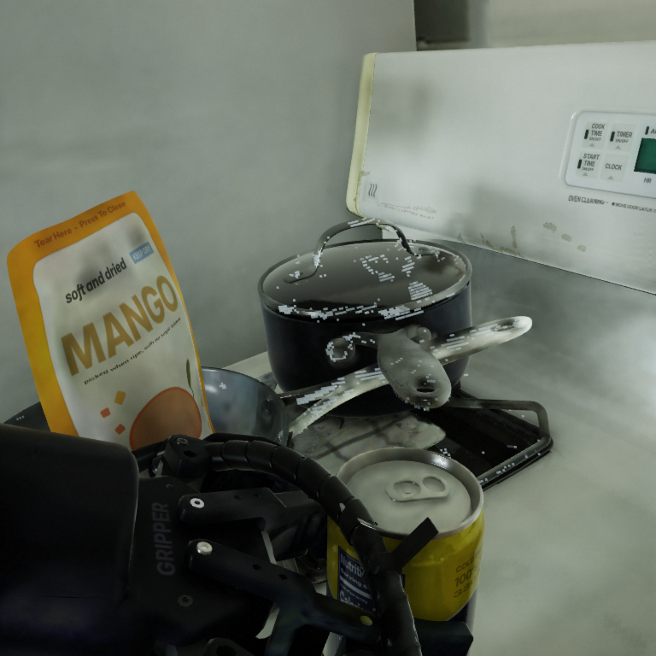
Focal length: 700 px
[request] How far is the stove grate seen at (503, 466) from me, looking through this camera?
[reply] 498 mm.
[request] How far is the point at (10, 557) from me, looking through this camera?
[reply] 185 mm.
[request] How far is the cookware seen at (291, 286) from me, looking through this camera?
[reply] 522 mm.
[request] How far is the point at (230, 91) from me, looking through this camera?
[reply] 641 mm.
